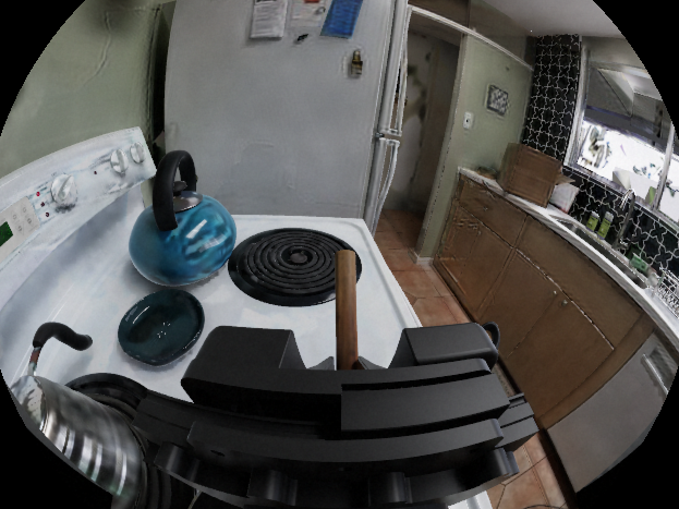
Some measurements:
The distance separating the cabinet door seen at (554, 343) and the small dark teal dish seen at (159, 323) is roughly 60 in.
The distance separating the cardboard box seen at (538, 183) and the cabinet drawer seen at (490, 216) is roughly 16 in.
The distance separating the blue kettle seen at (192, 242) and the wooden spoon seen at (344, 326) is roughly 11 in.
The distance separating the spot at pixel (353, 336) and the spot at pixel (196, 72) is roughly 32 in.
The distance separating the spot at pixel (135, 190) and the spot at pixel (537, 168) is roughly 72 in.
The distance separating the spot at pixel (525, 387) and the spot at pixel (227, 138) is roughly 72 in.
